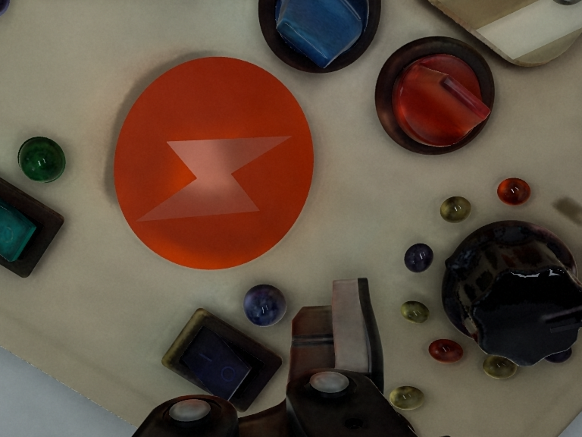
[request] Is the gripper's aim off the surface at (442, 67) by no more than 0.7in? Write 1 for yes and 0 for no.
[reply] 0
[request] Which direction, left or right, aligns the end effector with the surface at (51, 434)? Reply in plain English.
[reply] For the surface at (51, 434), it's left.
[request] Question for the scene: gripper goes 4in ahead in its facing direction — is the surface at (51, 434) still beyond it? Write 1 for yes and 0 for no.
[reply] 0
